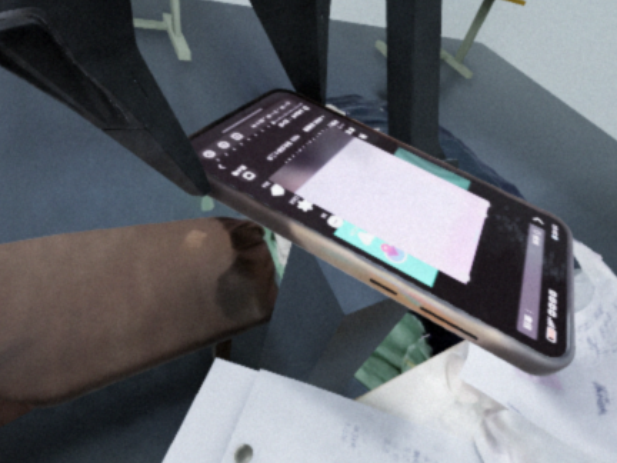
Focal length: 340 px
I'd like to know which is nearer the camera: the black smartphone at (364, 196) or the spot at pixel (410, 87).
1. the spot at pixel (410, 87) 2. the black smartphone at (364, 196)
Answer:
2. the black smartphone at (364, 196)
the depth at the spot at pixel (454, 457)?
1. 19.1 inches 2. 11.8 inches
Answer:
2. 11.8 inches
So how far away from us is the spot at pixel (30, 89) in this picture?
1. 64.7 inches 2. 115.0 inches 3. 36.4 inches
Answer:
1. 64.7 inches
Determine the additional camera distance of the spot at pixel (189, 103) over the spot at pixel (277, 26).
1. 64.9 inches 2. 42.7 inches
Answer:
1. 64.9 inches
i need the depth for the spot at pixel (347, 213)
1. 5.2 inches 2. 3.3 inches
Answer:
1. 5.2 inches
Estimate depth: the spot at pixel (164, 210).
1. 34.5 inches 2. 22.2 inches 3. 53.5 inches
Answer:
3. 53.5 inches
